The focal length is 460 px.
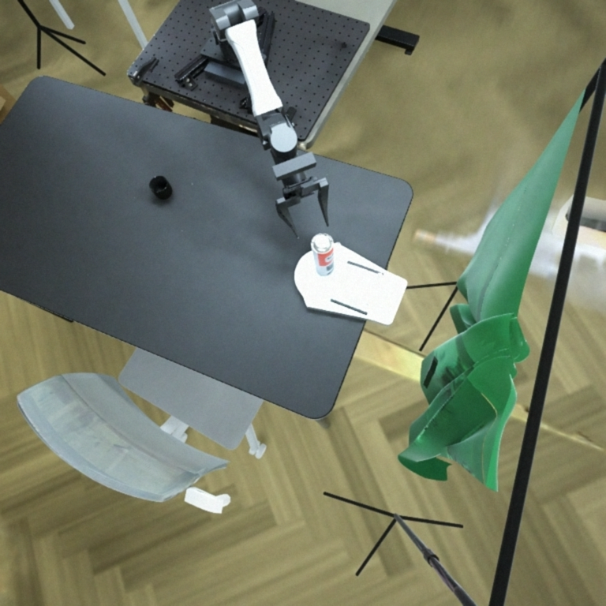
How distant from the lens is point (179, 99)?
4.657ft

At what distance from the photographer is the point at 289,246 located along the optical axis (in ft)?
4.011

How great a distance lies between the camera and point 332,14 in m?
1.444

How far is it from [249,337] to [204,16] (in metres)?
1.089

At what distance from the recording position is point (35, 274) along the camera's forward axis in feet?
4.157

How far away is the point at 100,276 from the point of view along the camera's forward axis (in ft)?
4.089

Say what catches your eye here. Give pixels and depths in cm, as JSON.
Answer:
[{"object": "white can", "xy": [325, 255], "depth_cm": 103.6}, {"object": "rounded cylinder", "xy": [159, 189], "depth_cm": 130.8}, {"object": "flat plate", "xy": [367, 289], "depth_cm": 114.3}]

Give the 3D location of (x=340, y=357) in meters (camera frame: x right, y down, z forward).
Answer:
(0.092, 0.134, 1.117)

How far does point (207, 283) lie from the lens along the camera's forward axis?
47.67 inches

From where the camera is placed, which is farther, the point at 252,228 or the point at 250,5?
the point at 252,228

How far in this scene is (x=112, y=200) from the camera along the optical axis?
1319 mm

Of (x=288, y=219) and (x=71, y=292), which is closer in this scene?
(x=288, y=219)

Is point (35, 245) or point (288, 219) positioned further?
point (35, 245)

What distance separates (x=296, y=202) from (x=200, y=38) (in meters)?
0.774

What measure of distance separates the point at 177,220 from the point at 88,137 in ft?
1.402

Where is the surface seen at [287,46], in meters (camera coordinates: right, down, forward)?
(-0.048, -0.796, 1.418)

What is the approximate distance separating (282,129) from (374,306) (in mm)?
465

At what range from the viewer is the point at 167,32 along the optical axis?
147.6 cm
